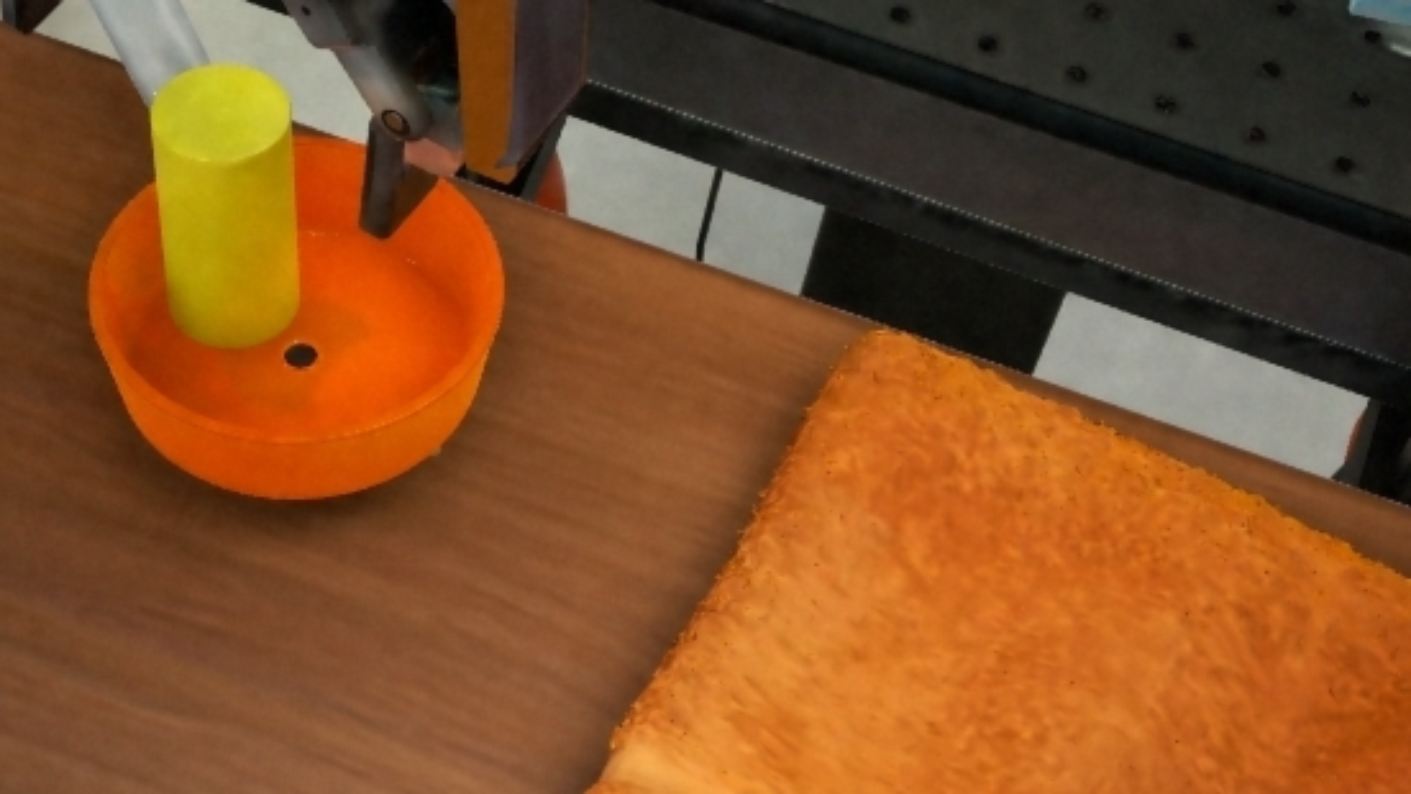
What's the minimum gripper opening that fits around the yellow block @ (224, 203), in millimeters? 29 mm.
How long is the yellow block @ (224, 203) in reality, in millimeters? 65 mm.
